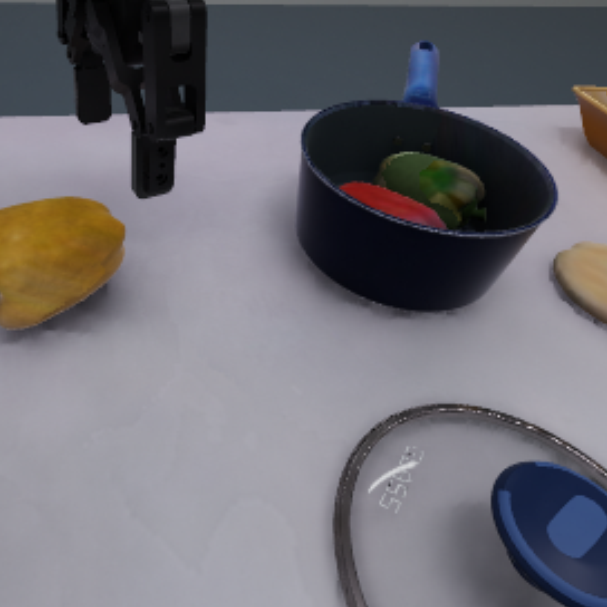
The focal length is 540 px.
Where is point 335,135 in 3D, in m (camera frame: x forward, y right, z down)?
(0.448, 0.020, -0.148)

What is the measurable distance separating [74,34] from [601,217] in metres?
0.483

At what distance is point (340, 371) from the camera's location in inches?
14.41

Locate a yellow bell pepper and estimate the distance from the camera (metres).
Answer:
(59, 255), 0.297 metres

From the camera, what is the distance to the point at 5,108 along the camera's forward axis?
5.818 ft

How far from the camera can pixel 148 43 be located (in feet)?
0.632

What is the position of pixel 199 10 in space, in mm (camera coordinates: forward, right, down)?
(193, -43, -120)

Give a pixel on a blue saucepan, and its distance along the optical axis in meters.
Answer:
(373, 253), 0.368 meters

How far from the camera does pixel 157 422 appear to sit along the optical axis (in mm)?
312

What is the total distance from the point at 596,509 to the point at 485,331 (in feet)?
0.510

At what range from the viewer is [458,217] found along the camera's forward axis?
0.441 m

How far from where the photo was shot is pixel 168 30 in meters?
0.189

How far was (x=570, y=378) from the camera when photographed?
406 mm

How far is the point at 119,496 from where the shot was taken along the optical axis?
0.923 ft
